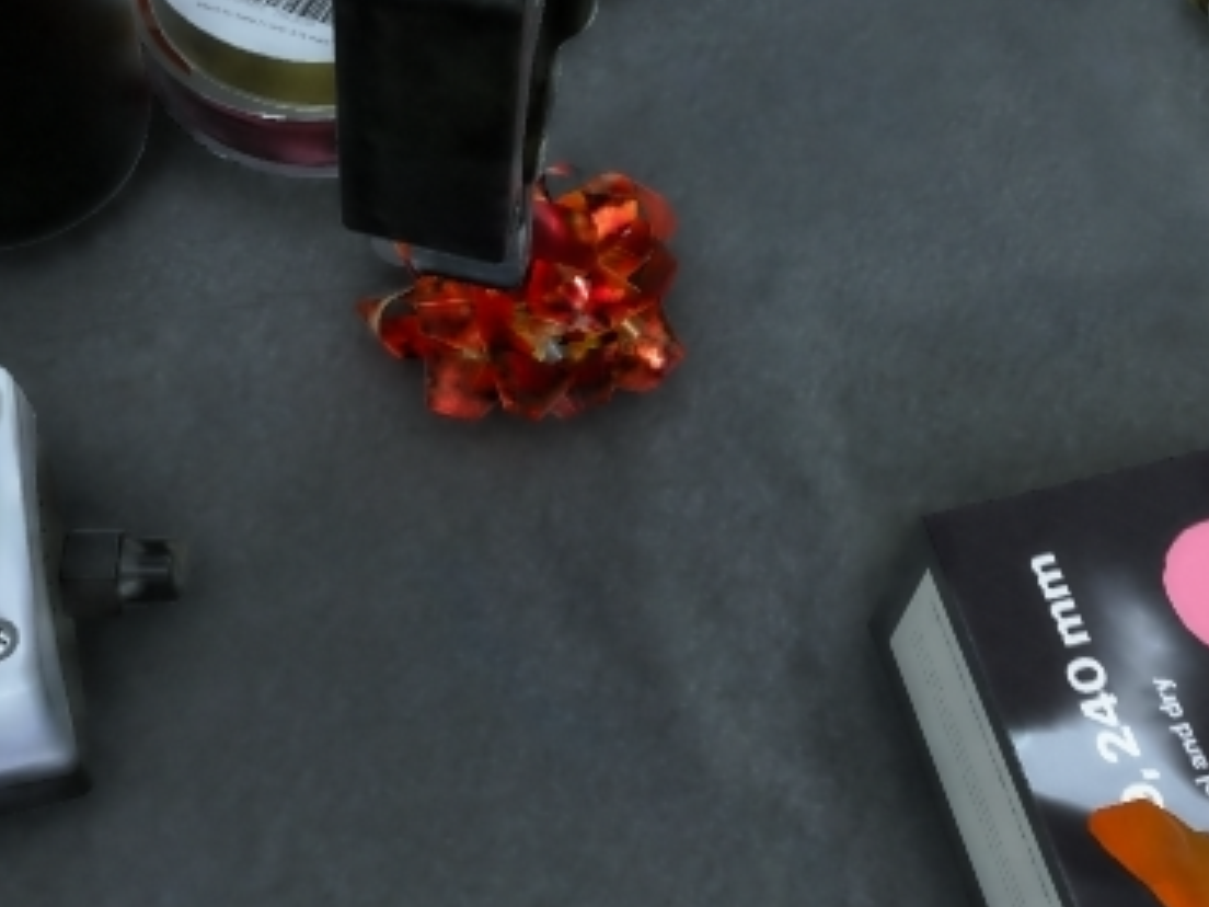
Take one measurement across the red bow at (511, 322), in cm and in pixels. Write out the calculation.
True size: about 6.5 cm
Opposite edges: (423, 366), (666, 245)
Size in pixels = sqrt((666 - 423)^2 + (366 - 245)^2) = 271 px
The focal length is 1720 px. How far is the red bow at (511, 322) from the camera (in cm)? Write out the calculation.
Distance from the camera = focal length * true size / size in pixels = 1720 * 6.5 / 271 = 41.3 cm
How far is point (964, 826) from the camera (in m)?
0.344
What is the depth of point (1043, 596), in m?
0.326
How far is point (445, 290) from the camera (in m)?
0.390
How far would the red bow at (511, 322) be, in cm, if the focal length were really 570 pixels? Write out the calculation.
Distance from the camera = focal length * true size / size in pixels = 570 * 6.5 / 271 = 13.7 cm
